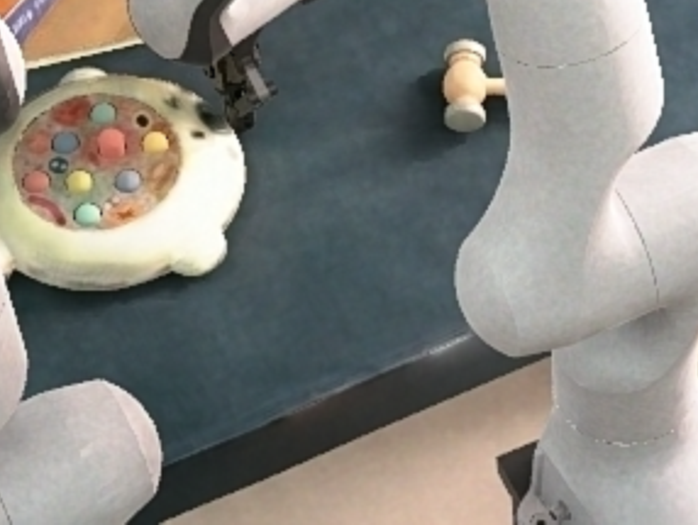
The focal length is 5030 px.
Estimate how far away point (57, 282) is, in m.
4.097
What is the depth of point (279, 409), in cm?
403.2
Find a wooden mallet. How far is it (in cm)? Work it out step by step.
Pixel: (472, 86)
Endpoints: (474, 41), (474, 128)
Apparent size = 128 − 41 = 87 px
Real size ≈ 7.6 cm
Depth = focal length × real size / apparent size = 5030 × 7.6 / 87 = 439.4 cm
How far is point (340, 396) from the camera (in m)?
4.043
